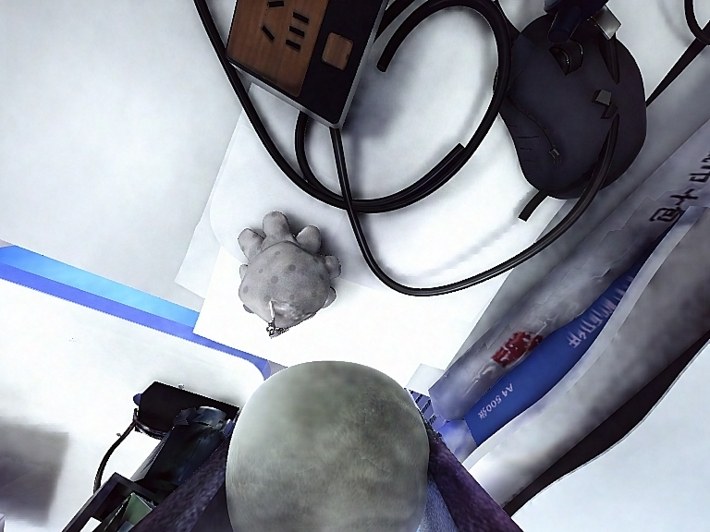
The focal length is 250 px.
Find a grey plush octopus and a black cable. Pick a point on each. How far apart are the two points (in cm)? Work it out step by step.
Grey plush octopus: pixel (279, 269), depth ≈ 15.3 cm
Black cable: pixel (406, 28), depth ≈ 15.2 cm
Difference across the image ≈ 16.8 cm
Depth difference = 15.3 - 15.2 = 0.1 cm
Straight-line distance = sqrt(difference across the image^2 + depth difference^2) = sqrt(16.8^2 + 0.1^2) = 16.8 cm
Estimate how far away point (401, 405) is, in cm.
6.5
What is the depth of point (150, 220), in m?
0.20
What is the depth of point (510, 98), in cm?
15.7
